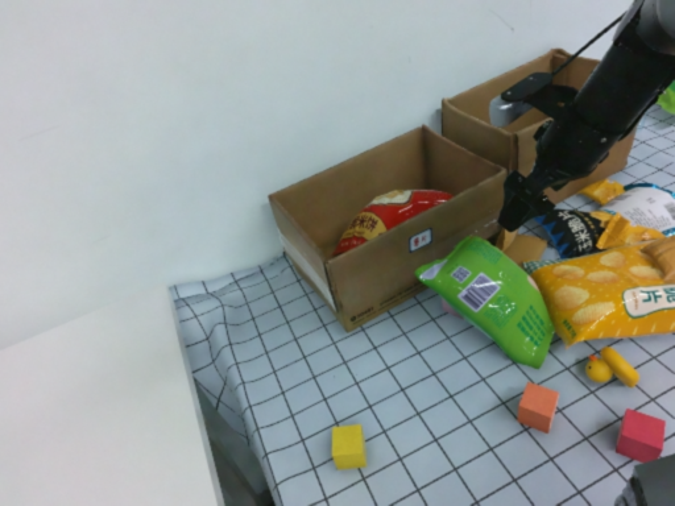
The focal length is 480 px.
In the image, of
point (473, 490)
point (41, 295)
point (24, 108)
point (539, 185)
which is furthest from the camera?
point (41, 295)

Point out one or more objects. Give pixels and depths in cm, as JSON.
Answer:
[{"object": "yellow cube", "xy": [352, 453], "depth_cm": 52.7}, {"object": "orange cube", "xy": [541, 405], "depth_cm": 52.8}, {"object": "yellow rubber duck", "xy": [596, 374], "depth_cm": 55.9}, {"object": "green snack bag", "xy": [488, 274], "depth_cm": 60.9}, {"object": "dark pink cube", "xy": [649, 444], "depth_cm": 47.4}]

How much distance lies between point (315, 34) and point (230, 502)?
1.106 m

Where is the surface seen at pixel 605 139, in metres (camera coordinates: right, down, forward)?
(0.255, -0.108, 0.452)

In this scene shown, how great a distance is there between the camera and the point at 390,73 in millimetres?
780

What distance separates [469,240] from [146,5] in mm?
515

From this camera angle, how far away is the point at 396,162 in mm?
848

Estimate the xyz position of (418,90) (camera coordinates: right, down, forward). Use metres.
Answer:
(0.140, -0.281, 0.821)

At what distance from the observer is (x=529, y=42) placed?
87.5 cm

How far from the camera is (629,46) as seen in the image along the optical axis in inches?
15.72

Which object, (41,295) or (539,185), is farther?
(41,295)

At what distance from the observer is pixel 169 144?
26.82 inches

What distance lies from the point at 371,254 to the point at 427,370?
171 mm

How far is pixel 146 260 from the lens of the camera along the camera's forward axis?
0.759m

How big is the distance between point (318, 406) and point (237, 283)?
0.960 feet

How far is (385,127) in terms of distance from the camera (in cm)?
83.0

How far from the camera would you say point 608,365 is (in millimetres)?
556

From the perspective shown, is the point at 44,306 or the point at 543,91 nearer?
the point at 543,91
